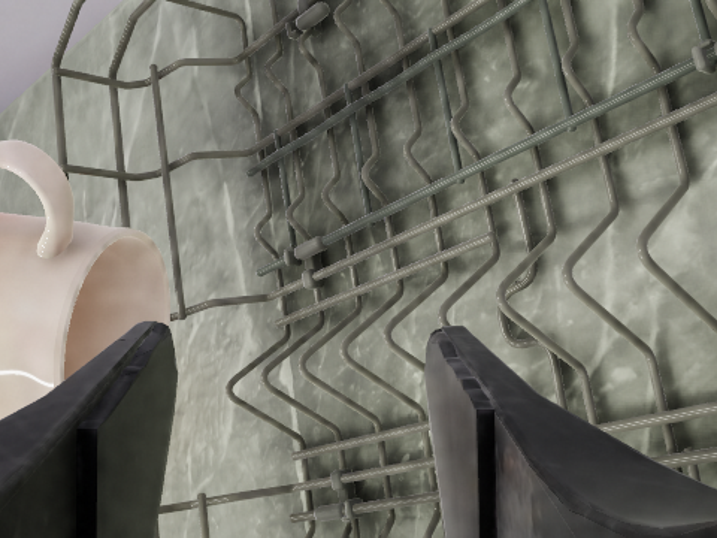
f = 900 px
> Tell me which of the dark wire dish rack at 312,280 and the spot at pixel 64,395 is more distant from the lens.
dark wire dish rack at 312,280
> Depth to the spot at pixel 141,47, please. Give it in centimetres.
62.2
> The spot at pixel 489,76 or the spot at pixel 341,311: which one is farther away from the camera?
spot at pixel 341,311
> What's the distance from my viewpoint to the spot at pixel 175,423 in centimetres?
56.9
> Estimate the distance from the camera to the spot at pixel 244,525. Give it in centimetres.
51.0
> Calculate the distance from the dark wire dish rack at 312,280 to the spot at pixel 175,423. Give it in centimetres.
17.2
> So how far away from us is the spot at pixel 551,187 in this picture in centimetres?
36.4
